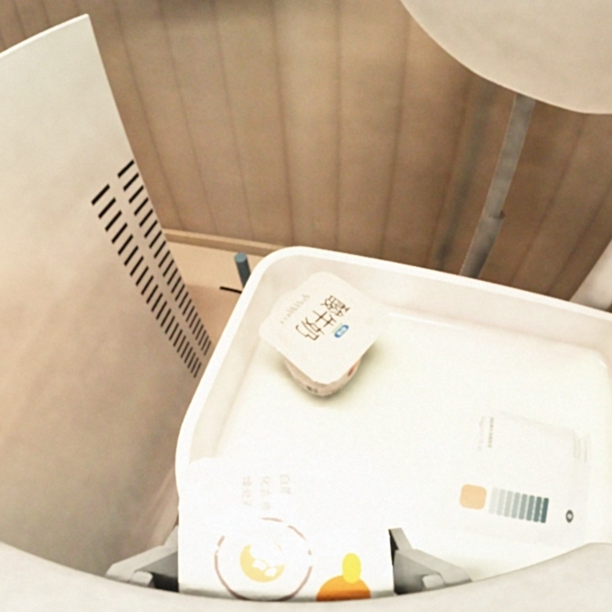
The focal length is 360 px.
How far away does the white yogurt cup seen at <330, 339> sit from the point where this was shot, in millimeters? 215 mm.
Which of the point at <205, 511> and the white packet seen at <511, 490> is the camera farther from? The white packet seen at <511, 490>.
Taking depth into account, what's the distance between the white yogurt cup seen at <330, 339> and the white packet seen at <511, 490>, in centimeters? 16.7 cm.
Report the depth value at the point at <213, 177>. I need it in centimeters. 53.6 cm.
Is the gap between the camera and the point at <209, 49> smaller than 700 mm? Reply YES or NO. YES.
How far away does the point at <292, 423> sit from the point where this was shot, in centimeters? 24.6 cm.
